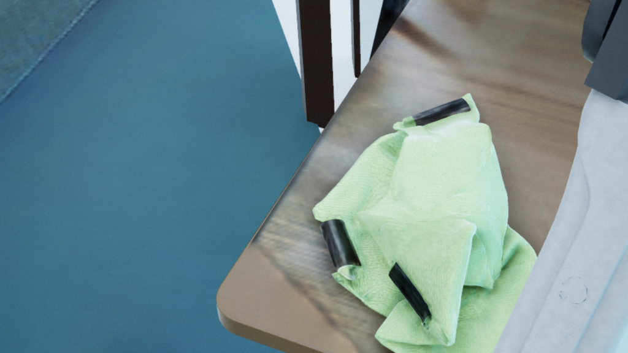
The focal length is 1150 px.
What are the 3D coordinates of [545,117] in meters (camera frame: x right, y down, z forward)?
(0.186, -0.047, 0.926)

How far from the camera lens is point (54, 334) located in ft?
5.517

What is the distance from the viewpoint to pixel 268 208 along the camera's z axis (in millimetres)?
1833

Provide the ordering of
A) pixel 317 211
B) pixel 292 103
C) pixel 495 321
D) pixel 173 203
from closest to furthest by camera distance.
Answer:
pixel 495 321 → pixel 317 211 → pixel 173 203 → pixel 292 103

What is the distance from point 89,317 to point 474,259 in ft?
3.363

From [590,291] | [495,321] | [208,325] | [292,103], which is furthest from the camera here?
[292,103]

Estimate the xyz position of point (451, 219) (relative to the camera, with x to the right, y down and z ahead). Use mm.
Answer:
(93, 29, 779)

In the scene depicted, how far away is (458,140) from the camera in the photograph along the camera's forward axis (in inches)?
33.17

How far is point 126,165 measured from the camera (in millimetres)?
1914

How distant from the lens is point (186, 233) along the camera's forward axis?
1.805 metres

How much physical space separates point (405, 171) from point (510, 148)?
0.125m

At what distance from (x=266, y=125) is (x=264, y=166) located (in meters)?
0.097

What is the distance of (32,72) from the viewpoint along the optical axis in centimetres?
208.8

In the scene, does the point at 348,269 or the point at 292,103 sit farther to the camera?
the point at 292,103

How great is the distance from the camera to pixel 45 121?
199.7 cm

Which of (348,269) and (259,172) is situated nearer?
(348,269)

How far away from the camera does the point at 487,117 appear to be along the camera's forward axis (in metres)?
0.929

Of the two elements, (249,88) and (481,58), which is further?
(249,88)

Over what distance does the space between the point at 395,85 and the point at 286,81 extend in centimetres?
109.0

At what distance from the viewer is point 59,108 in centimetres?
201.8

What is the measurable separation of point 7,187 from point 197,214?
32.8cm

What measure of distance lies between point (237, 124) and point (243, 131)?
0.067ft

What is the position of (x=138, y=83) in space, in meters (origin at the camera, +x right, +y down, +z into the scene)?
(-0.313, -0.166, 2.053)
